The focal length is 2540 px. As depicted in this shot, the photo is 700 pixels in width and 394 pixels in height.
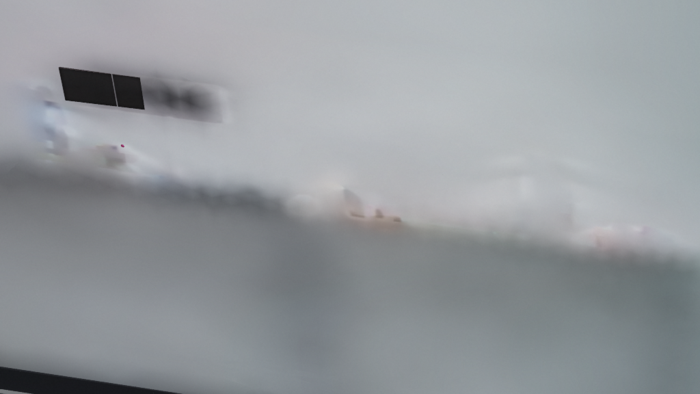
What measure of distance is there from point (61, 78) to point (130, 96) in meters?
0.114

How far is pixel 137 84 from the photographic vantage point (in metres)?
4.043

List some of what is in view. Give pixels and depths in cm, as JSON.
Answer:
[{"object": "dark wall socket", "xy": [92, 86], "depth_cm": 406.8}]

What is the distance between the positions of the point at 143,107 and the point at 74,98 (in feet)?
0.379

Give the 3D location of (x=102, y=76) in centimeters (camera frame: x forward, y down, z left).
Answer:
(404.2, -19.2, 39.4)

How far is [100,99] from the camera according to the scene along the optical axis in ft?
13.424

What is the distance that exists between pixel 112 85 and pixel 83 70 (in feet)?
0.175

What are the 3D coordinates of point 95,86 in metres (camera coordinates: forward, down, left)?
(4.067, -0.177, 0.407)

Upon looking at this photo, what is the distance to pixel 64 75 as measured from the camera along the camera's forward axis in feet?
13.315

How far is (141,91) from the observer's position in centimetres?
405.5

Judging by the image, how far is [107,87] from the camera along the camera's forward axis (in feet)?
13.333

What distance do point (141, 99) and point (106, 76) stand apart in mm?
71

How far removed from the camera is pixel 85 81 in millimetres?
4060

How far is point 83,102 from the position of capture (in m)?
4.106

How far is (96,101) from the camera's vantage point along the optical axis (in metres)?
4.098
